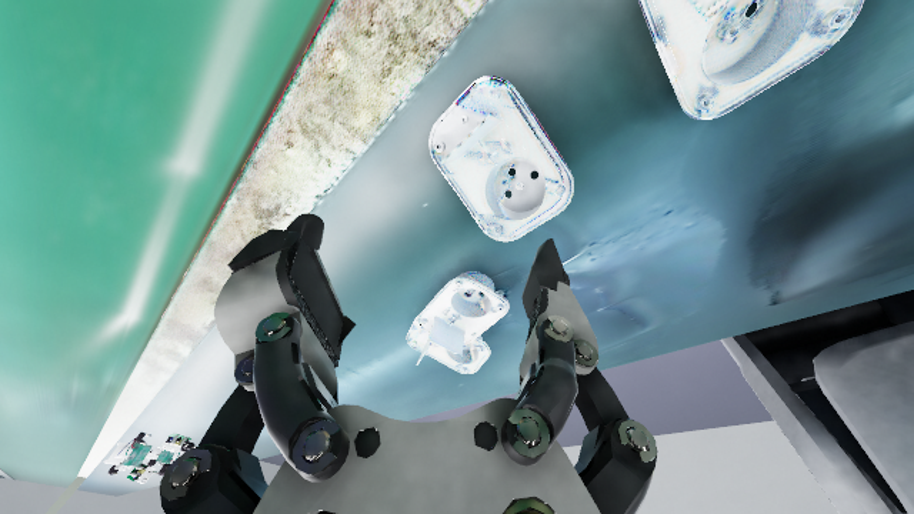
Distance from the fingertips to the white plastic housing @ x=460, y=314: 12.2 centimetres.
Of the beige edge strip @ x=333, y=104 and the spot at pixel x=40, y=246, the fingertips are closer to the beige edge strip.
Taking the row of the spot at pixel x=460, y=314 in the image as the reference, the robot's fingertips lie above it.
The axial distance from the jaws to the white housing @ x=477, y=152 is 5.1 centimetres.
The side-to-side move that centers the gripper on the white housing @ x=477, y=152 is 2.5 centimetres to the right.
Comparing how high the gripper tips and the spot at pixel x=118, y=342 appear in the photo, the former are higher.
